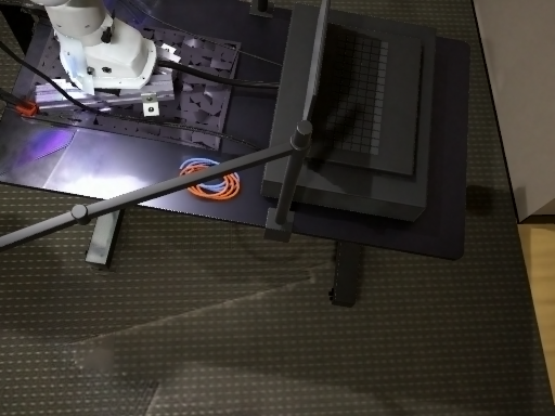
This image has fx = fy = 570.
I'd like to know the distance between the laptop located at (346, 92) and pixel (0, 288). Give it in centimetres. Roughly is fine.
Roughly 134 cm
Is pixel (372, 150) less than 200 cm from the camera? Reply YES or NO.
YES
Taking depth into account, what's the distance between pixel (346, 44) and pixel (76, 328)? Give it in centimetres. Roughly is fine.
Roughly 125 cm
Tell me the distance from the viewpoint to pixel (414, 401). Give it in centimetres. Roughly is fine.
Roughly 188 cm
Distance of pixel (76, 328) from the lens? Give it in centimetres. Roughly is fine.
Roughly 186 cm
